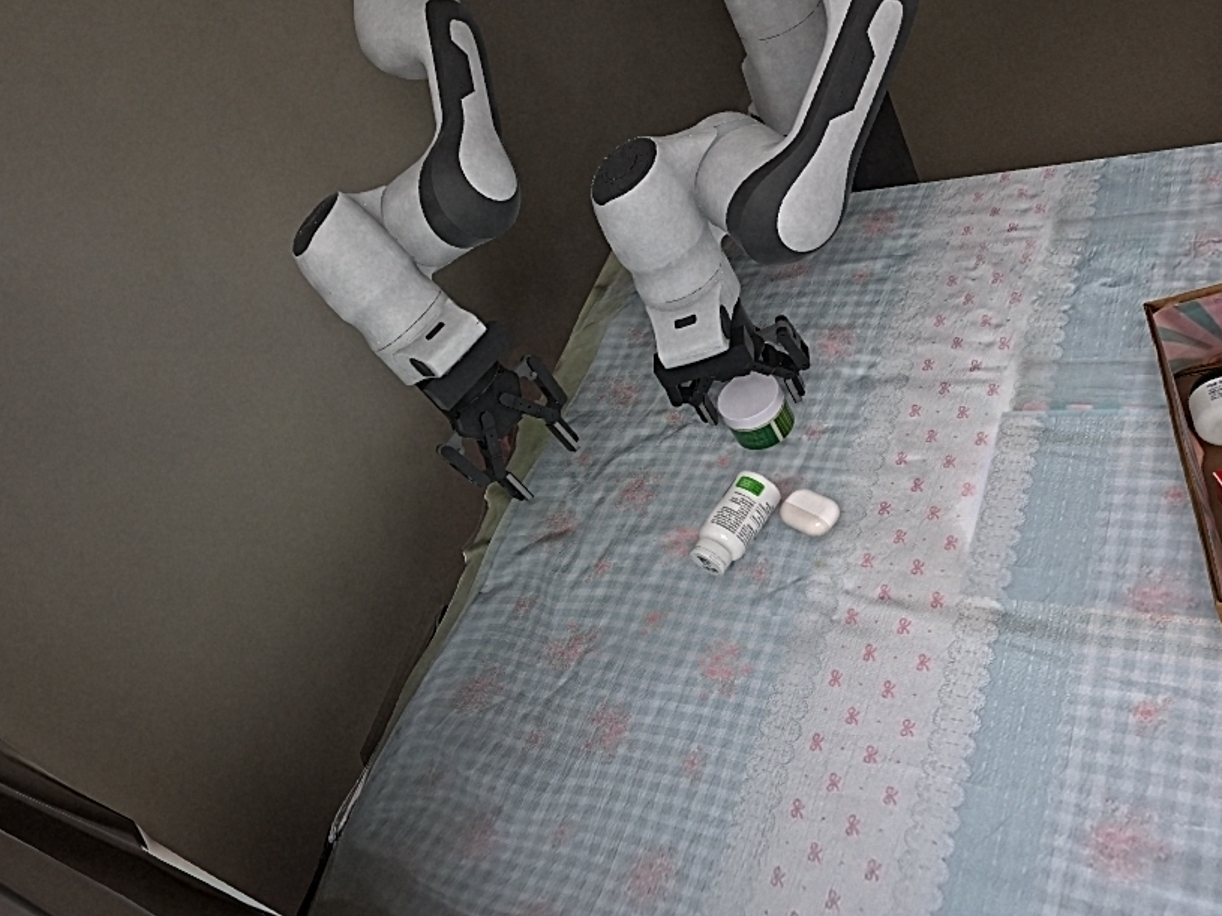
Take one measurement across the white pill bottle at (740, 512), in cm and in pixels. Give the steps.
Physical size ≈ 8.2 cm
Edge pixels: (719, 544), (765, 478)
Size in the image = √((765 - 719)² + (544 - 478)²) = 80 px
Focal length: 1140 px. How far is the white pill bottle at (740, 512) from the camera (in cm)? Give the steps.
Depth = focal length × physical size / size in the image = 1140 × 8.2 / 80 = 116.8 cm
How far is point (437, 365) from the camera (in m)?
1.014
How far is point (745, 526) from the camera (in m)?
1.114
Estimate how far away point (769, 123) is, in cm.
155.1
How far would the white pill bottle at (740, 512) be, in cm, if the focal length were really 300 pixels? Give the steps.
Depth = focal length × physical size / size in the image = 300 × 8.2 / 80 = 30.8 cm
